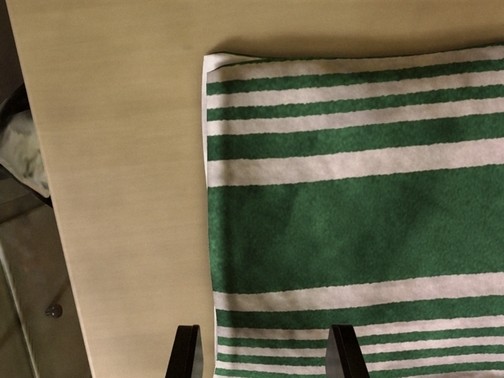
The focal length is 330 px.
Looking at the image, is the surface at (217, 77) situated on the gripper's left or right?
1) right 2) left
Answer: 2
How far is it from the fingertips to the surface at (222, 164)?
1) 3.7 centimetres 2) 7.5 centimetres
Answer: 2
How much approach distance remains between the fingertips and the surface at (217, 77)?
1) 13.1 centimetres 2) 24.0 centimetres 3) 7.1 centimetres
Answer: 3
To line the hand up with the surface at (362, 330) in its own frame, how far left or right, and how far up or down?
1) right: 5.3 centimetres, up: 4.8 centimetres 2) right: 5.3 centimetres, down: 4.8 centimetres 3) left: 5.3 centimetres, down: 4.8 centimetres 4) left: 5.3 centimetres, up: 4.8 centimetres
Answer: 2
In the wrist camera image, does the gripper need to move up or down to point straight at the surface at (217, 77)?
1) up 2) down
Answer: 1
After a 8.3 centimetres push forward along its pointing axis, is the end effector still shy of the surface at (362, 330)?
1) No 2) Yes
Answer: 1
